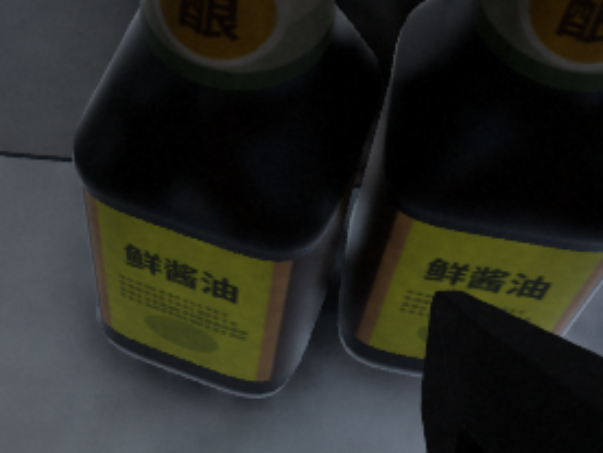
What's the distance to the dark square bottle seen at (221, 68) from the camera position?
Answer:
Around 20.0 centimetres
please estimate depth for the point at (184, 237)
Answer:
Around 23.5 centimetres
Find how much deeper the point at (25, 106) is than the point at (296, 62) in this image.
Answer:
Around 11.2 centimetres
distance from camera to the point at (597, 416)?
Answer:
Around 6.4 centimetres
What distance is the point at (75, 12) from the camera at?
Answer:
Around 27.8 centimetres
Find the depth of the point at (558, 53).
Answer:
Around 20.6 centimetres
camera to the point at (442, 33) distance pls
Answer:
Around 23.2 centimetres
